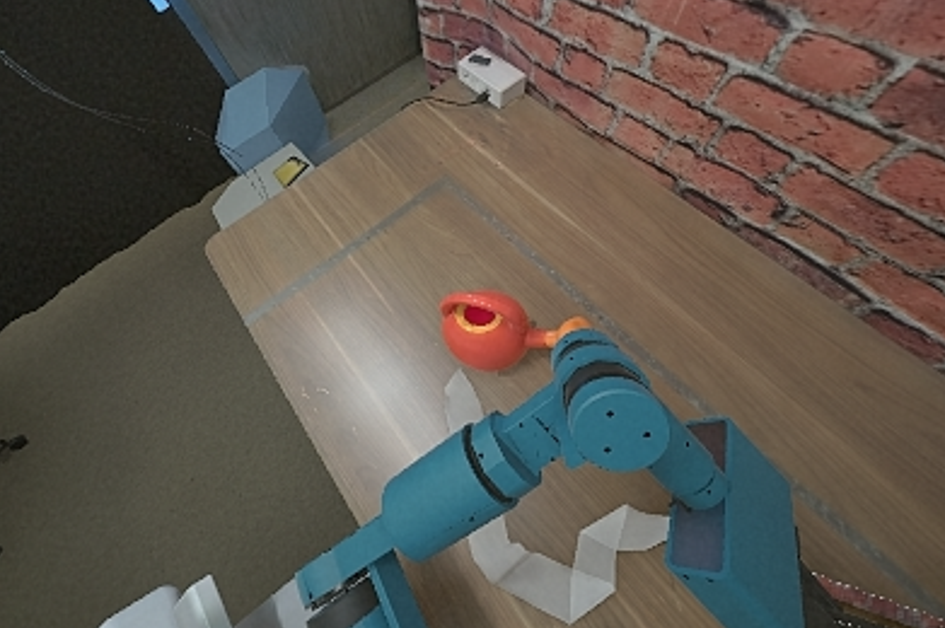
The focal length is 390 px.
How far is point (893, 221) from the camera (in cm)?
45.7
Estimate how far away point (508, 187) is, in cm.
73.8
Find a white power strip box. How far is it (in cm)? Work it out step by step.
Location: (482, 64)
Endpoints: (465, 58), (518, 96)
Span in the image = √((518 - 465)² + (96 - 58)²) = 65 px
Actual span ≈ 14.5 cm
Distance from the camera = focal length × actual span / span in the image = 390 × 14.5 / 65 = 87.0 cm
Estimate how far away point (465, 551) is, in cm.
50.2
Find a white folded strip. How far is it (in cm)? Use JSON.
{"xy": [569, 588], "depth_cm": 47.1}
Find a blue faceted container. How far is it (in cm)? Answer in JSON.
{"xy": [276, 124], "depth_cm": 174.8}
